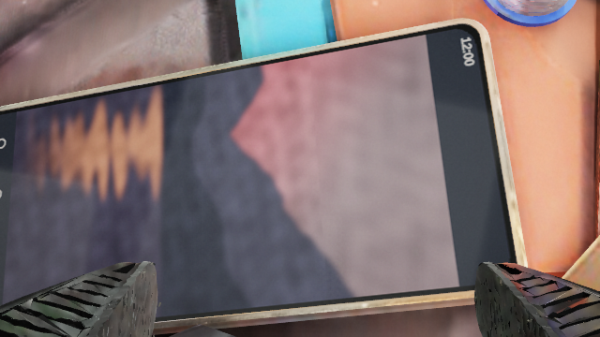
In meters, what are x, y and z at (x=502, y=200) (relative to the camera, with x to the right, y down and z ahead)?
(0.052, 0.008, 0.180)

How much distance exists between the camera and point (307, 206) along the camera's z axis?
0.19 m

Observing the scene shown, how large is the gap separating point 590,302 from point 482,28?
0.361ft

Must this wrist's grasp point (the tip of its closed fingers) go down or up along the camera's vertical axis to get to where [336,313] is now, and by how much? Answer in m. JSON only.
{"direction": "down", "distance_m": 0.019}

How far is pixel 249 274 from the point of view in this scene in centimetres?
19.3

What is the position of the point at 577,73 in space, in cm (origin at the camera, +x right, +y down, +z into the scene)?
(8.3, -2.8, 21.0)

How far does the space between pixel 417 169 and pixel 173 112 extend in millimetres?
77

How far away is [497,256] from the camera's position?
17.7 centimetres

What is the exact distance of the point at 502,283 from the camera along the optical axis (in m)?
0.11

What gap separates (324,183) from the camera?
7.68 inches

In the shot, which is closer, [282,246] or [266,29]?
[282,246]

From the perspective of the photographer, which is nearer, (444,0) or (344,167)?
(344,167)

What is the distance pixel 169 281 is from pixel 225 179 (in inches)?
1.30

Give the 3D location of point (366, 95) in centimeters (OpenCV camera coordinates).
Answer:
(1.9, -2.1, 20.0)

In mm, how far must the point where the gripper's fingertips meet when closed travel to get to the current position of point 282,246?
63

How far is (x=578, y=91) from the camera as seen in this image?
0.21m

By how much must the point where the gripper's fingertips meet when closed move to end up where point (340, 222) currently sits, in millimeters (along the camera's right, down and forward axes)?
(8, -4, 59)

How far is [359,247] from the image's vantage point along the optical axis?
187 mm

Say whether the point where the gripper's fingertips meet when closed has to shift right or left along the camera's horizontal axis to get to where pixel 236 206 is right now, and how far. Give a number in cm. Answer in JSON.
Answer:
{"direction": "left", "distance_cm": 2.1}

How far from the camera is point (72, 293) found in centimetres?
10.6

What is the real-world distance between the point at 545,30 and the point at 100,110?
0.14 metres

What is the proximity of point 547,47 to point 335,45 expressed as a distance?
0.07m

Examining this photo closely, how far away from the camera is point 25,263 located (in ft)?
0.70

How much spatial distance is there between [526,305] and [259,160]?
0.11m
